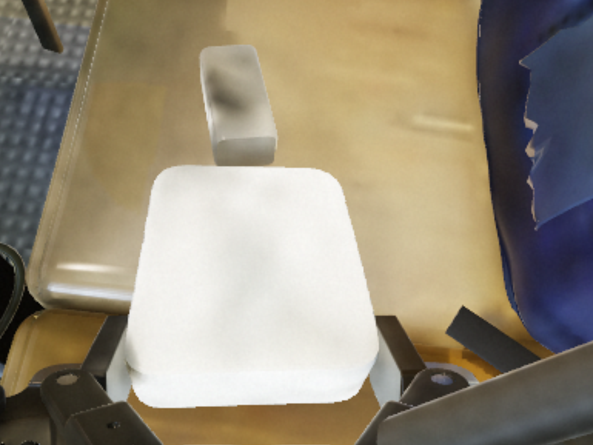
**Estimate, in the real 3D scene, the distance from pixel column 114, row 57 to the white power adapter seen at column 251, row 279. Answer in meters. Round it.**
0.32 m

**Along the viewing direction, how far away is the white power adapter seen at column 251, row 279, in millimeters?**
190 mm

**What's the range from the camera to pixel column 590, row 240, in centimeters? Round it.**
33 cm

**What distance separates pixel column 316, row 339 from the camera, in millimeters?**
179 mm

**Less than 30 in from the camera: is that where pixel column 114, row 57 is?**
yes

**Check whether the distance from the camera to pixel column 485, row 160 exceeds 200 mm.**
yes

